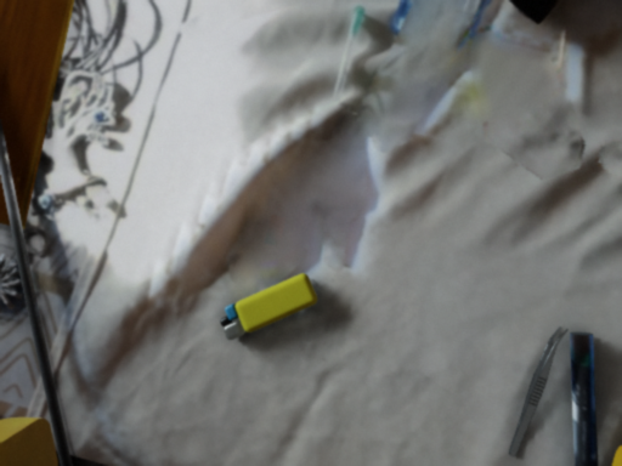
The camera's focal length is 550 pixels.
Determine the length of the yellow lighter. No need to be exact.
From one end to the other, the yellow lighter is roughly 6 cm.
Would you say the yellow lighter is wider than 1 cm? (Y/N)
Y
